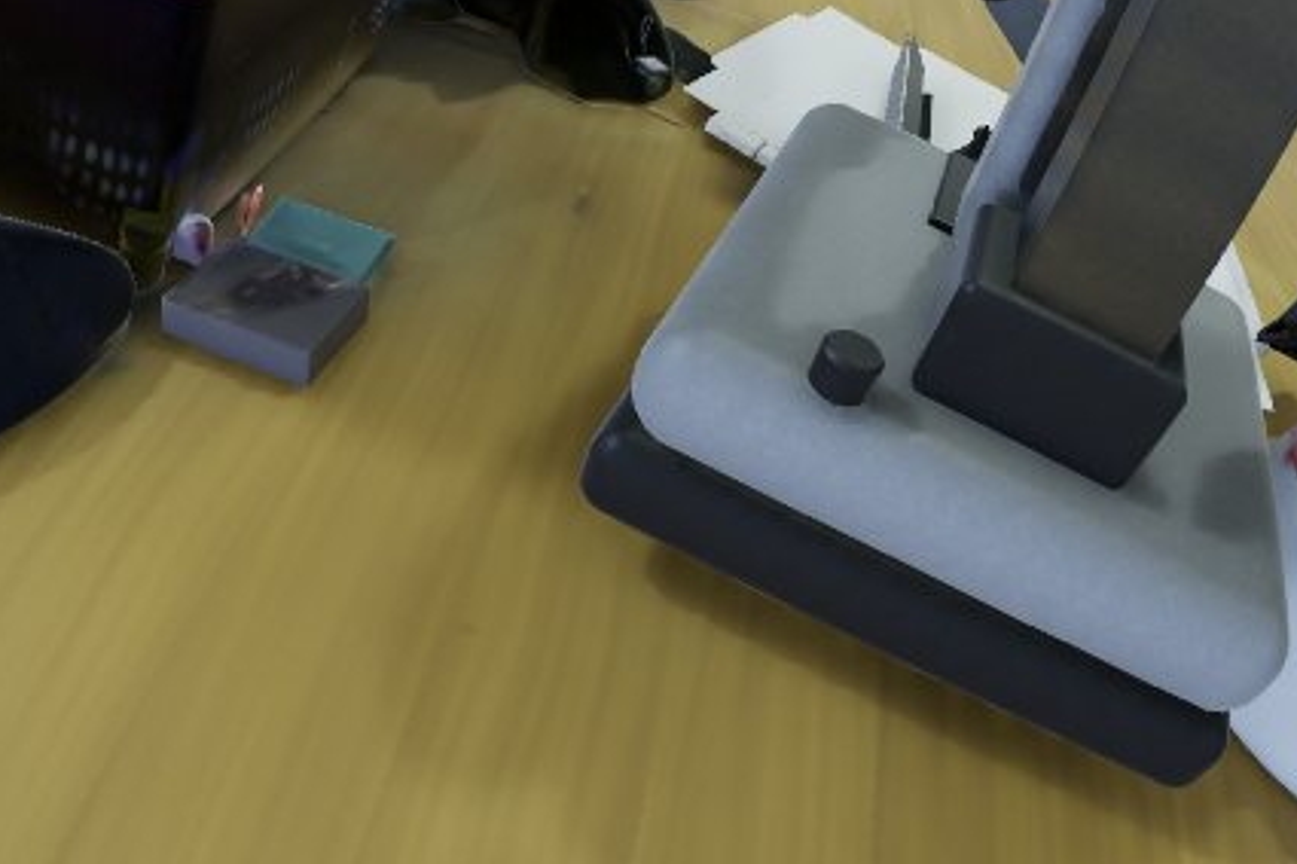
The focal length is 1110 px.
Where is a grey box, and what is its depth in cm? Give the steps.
Location: (279, 303)
Opposite edges: (183, 278), (348, 341)
Span in pixels = sqrt((348 - 183)^2 + (341 - 278)^2) = 177 px
Real span: about 13.9 cm
Distance = focal length * real span / span in pixels = 1110 * 13.9 / 177 = 87.2 cm
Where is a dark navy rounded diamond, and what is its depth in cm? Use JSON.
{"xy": [28, 319], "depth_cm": 71.9}
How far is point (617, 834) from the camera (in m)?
0.596
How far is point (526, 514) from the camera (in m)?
0.775
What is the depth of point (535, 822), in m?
0.593
